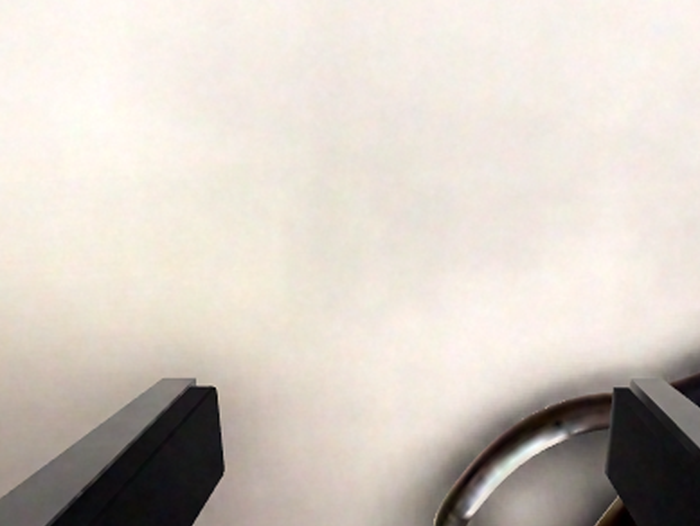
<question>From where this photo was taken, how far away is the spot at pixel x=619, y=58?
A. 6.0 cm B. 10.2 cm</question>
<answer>B</answer>
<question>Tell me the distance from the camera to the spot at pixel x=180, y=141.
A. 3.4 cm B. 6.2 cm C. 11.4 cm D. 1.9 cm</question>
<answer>C</answer>
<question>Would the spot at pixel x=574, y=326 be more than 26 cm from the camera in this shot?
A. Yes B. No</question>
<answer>B</answer>
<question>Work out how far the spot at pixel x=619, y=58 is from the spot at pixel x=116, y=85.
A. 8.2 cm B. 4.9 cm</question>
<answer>A</answer>
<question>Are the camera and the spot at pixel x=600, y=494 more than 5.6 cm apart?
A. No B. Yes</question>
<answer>B</answer>
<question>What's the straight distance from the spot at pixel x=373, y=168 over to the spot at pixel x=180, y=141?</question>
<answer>3.2 cm</answer>
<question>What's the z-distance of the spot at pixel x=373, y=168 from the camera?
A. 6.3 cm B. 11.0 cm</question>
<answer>B</answer>
